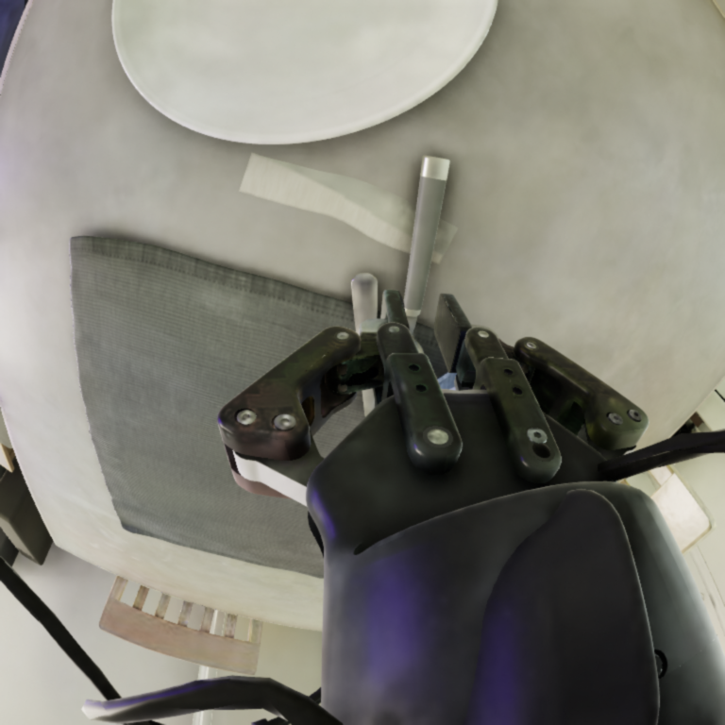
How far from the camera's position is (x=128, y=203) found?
0.575 feet

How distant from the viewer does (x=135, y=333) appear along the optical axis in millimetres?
225

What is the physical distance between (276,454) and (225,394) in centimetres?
19.4

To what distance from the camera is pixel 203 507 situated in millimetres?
357

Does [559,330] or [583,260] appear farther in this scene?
[559,330]

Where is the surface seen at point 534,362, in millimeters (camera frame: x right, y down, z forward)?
(62, 0, 119)

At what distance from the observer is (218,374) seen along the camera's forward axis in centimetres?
24.9

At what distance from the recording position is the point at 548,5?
109mm

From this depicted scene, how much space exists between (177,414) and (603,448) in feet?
0.966

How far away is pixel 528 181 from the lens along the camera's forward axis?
0.582ft

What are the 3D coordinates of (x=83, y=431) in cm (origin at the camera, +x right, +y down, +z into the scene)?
(-29.6, 7.4, 29.3)

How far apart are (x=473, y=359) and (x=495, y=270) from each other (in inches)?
4.65

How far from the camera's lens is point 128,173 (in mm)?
164

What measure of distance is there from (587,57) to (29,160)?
1.223ft

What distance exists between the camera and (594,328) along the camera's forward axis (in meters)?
0.237

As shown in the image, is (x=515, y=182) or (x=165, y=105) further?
(x=515, y=182)

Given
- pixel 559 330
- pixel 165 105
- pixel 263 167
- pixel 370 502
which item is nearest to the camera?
pixel 370 502

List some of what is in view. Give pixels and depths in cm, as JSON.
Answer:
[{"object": "chair", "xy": [157, 632], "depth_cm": 60.4}]
